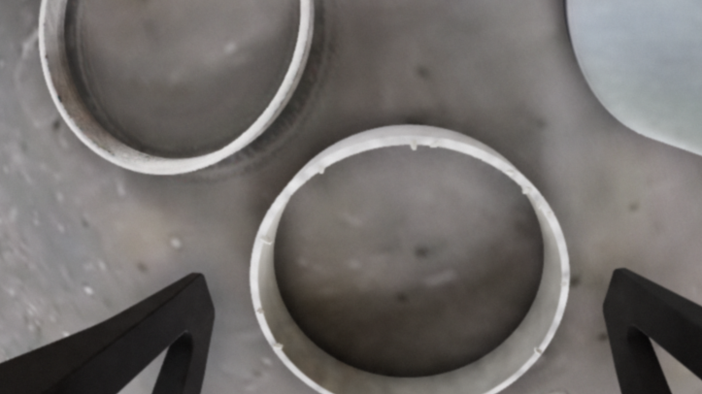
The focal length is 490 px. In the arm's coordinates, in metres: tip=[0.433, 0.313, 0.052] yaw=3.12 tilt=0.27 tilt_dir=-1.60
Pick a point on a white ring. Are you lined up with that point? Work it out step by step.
White ring: at (62, 85)
Going straight down, the gripper lands at: (409, 276)
Gap right in the picture ≈ -0.092 m
Gap up in the picture ≈ 0.052 m
Picture right, in the arm's axes = (cos(yaw), sin(yaw)) = (cos(3.12), sin(3.12)) = (-1.000, 0.022)
Picture up, in the arm's axes = (-sin(yaw), cos(yaw)) = (-0.022, -1.000)
Move = gap right * picture right + gap up * picture up = -0.092 * (-1.000, 0.022) + 0.052 * (-0.022, -1.000) = (0.091, -0.054) m
New position = tip + move = (0.433, 0.313) + (0.091, -0.054) = (0.524, 0.259) m
Distance to move = sqrt(0.091^2 + (-0.054)^2) = 0.106 m
Lined up (within 0.02 m)? 0.106 >= 0.02, so no
